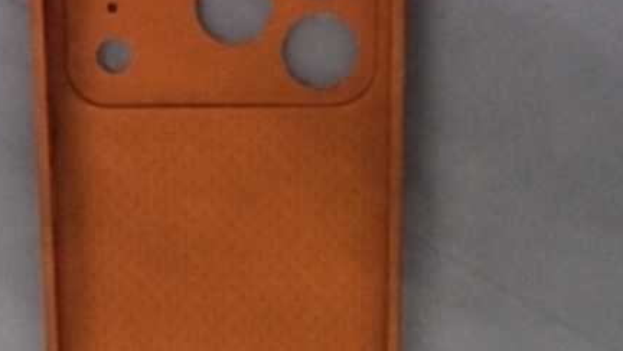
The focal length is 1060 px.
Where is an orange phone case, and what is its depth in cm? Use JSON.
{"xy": [217, 250], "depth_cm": 22.8}
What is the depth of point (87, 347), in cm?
23.4
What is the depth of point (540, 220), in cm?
22.8
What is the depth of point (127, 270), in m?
0.230
